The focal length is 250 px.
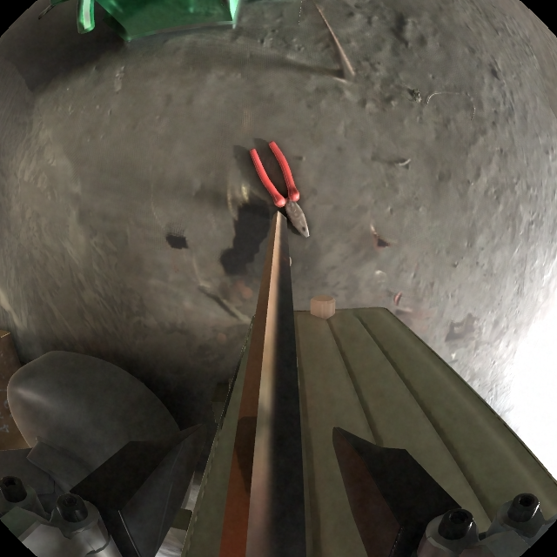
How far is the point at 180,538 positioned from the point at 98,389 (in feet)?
1.180

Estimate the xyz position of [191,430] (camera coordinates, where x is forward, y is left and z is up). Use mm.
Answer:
(70, 28, -50)

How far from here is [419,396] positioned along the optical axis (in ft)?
0.514

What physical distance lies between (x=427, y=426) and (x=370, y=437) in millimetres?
40

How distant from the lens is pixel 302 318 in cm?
32.5

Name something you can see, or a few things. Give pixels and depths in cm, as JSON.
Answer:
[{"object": "brown rod", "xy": [256, 467], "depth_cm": 6.3}, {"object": "red handled pliers", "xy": [298, 220], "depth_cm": 47.2}]

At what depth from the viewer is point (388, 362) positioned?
212 mm

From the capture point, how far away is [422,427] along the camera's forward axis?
0.124 metres

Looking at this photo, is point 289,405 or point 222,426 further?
point 222,426

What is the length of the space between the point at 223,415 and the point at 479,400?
0.634ft

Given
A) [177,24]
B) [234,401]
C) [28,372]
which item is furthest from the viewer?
[28,372]

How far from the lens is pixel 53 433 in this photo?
1.063 ft

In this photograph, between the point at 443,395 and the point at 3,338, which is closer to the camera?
the point at 443,395

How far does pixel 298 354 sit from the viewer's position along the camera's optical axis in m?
0.241

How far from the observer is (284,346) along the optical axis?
0.429ft

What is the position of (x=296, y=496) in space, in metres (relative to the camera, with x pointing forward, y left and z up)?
(0.062, -0.006, -0.072)

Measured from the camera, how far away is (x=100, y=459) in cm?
32.8

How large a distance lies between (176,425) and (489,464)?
63.5cm
